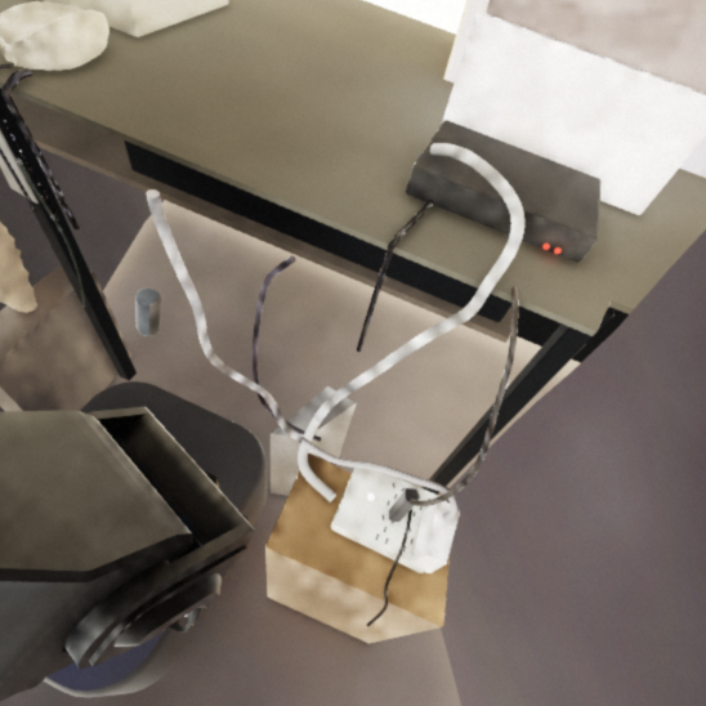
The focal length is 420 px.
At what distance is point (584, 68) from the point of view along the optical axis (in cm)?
49.0

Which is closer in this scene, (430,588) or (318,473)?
(430,588)

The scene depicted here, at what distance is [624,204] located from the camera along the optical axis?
573 millimetres

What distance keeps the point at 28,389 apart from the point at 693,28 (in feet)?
3.81

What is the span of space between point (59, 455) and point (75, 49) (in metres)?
0.62

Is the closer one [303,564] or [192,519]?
[192,519]

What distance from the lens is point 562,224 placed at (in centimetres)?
46.2

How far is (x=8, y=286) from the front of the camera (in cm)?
76.3

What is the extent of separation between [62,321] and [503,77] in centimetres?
90.6

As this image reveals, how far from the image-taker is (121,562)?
0.12 m

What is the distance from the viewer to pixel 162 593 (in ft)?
0.47

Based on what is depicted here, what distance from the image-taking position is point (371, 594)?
1.623 ft

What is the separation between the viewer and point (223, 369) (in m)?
0.42

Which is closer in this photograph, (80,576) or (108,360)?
(80,576)

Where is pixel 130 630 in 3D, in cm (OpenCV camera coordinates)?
(-7.0, 8.8, 13.5)

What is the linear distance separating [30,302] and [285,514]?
0.66 meters

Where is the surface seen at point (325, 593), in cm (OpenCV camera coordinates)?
(-3.8, 34.5, 59.6)
